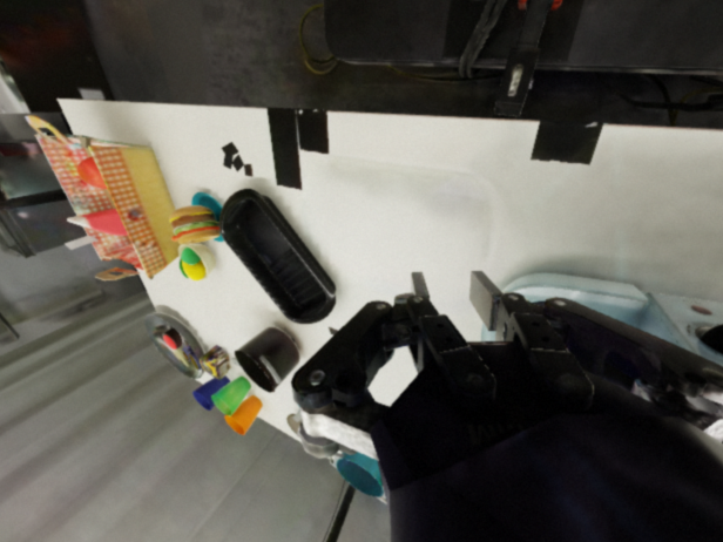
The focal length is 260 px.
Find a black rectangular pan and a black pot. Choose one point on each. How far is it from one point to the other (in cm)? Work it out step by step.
Black rectangular pan: at (275, 270), depth ~ 50.1 cm
Black pot: at (270, 370), depth ~ 48.2 cm
Offset in the image plane ~ 18.3 cm
Depth offset = 50.1 - 48.2 = 1.9 cm
Total distance = sqrt(offset in the image plane**2 + depth offset**2) = sqrt(18.3**2 + 1.9**2) = 18.4 cm
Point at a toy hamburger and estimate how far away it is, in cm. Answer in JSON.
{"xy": [190, 221], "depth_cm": 45.2}
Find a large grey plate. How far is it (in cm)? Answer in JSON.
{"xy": [154, 322], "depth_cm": 85.4}
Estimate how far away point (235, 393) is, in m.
0.728
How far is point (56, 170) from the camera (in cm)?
49.6
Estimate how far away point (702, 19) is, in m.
0.171
